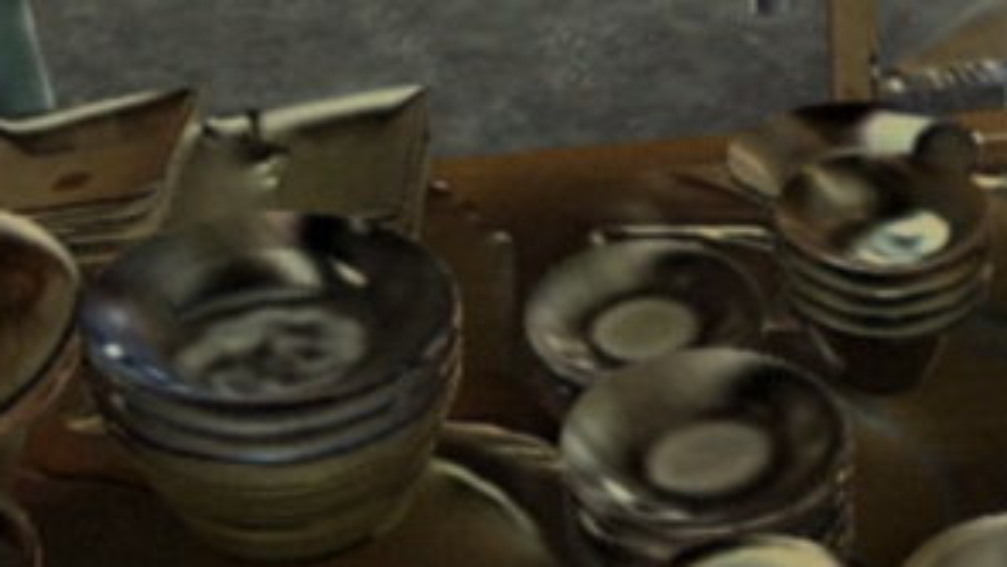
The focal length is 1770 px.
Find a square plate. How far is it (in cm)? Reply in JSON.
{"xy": [35, 169], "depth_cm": 84.8}
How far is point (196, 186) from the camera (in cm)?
83.0
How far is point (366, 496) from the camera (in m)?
0.628
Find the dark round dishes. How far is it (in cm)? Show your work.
Position in the image: (274, 322)
Opposite edges: (79, 339), (460, 339)
Size in the image = 460 - 79 = 381 px
Actual size ≈ 13.6 cm
Depth = focal length × actual size / size in the image = 1770 × 13.6 / 381 = 63.2 cm
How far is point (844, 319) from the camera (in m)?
0.687
